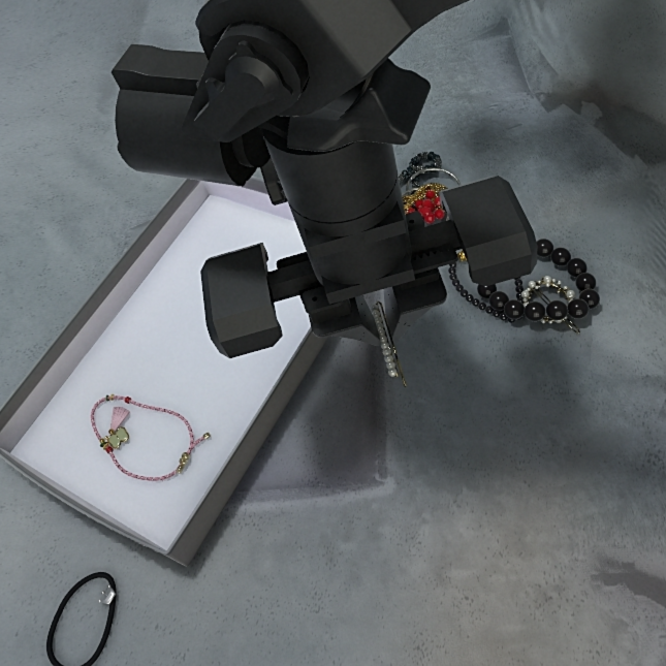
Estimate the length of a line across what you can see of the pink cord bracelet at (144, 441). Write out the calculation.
True span ≈ 5.8 cm
Edge pixels: (133, 477), (156, 407)
Apparent span = √((156 − 133)² + (477 − 407)²) = 74 px
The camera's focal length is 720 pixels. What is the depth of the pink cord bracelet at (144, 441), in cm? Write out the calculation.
Depth = focal length × true span ÷ apparent span = 720 × 5.8 ÷ 74 = 56.4 cm
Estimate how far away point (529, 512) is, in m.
0.474
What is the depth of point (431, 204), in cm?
62.4
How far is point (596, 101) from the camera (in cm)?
69.0
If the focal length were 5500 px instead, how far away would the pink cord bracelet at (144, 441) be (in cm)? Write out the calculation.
Depth = focal length × true span ÷ apparent span = 5500 × 5.8 ÷ 74 = 431.1 cm
